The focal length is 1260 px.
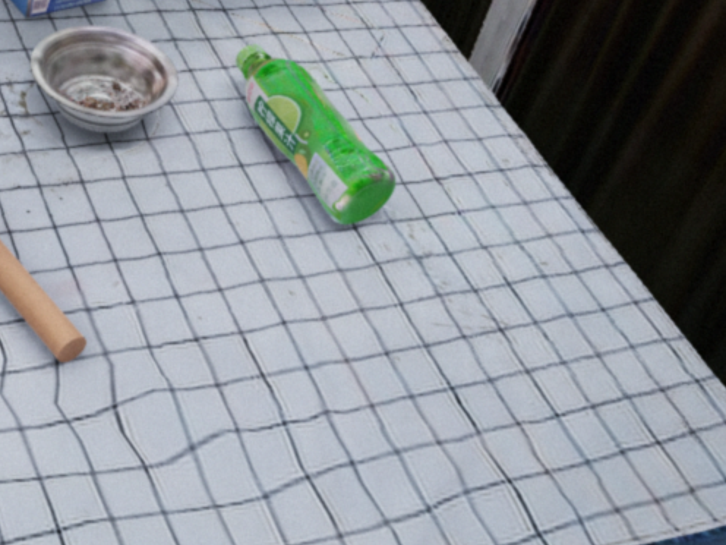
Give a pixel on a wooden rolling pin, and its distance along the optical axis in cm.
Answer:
[2,276], 96.5 cm

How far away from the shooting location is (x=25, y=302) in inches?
37.51

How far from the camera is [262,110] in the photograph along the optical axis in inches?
46.24

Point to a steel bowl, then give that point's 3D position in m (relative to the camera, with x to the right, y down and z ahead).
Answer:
(154, 72), at (-0.197, -0.188, 1.176)

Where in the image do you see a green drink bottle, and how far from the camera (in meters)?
(300, 120), 1.151 meters

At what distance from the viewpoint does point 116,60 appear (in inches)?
46.82

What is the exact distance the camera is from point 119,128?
3.734 feet

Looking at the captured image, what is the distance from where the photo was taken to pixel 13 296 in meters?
0.96

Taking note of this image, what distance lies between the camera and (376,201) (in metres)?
1.15

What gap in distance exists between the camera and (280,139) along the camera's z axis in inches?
45.80
